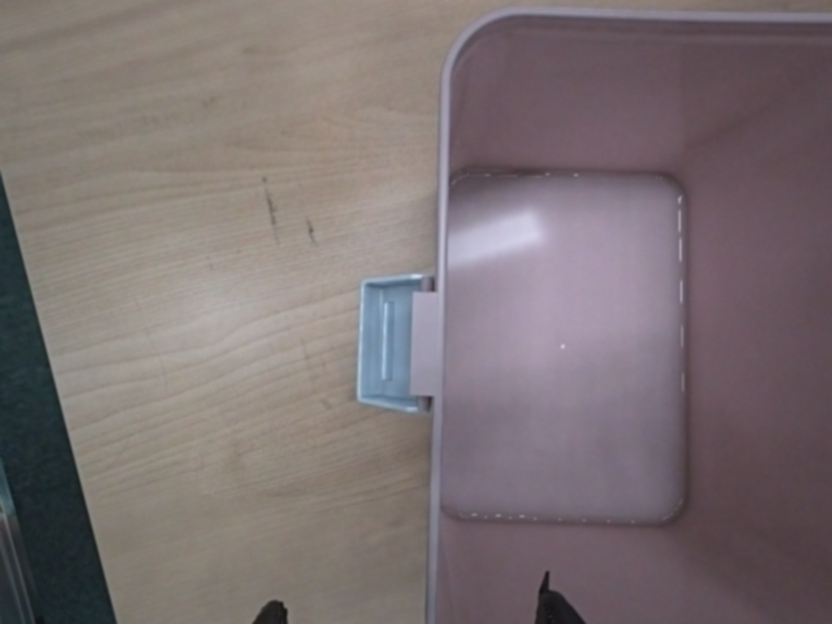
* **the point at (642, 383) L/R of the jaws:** Right
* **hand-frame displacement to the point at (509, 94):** Right: 4.1 centimeters, then up: 11.3 centimeters, then forward: 13.8 centimeters
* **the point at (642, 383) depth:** 25.3 centimeters
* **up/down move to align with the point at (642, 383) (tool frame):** Down: 3.6 centimeters
